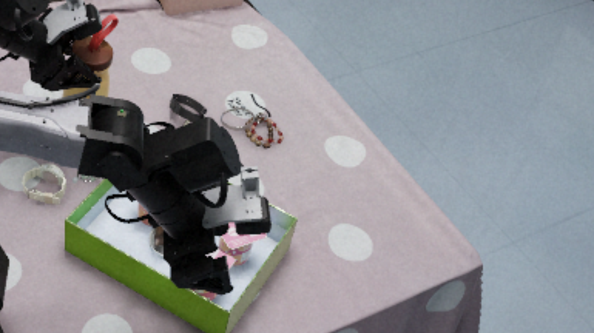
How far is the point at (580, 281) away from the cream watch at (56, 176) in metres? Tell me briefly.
Around 1.22 m, point to point.
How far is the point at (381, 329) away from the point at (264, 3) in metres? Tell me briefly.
Around 1.36 m, point to point.
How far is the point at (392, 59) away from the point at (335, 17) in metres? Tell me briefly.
Around 0.21 m, point to point.
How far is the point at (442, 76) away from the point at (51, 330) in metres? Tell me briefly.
Around 1.50 m, point to point.
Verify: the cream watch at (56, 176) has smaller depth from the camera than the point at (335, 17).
yes
